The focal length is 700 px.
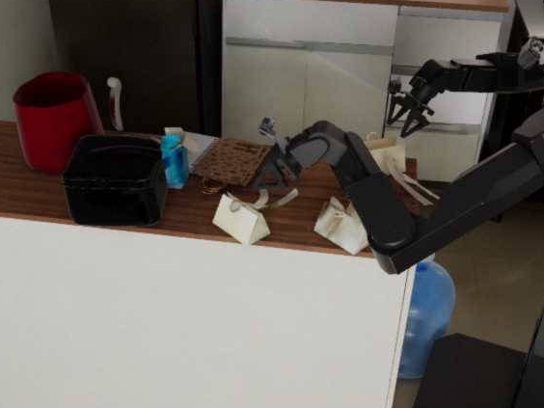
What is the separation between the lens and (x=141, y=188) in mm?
1624

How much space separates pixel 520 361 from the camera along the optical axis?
2236mm

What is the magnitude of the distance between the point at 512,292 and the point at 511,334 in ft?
0.795

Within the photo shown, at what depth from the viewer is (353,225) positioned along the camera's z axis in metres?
1.631

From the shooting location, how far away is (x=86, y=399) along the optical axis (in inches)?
83.99

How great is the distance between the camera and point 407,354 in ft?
7.880

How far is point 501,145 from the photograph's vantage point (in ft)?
9.994

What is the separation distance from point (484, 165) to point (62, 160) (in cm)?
111.1

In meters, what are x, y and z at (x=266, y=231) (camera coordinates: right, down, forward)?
(-0.013, 0.067, 1.680)

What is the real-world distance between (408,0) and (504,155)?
1.654m

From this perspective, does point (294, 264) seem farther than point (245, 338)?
No

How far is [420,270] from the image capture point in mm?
2322

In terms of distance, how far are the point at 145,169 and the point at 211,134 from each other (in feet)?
6.052

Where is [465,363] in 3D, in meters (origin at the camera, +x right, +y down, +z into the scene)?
(0.608, 0.501, 2.225)

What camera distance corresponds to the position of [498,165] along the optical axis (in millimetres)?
1305

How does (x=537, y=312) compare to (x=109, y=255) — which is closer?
(x=109, y=255)

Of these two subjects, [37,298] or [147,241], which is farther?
[37,298]
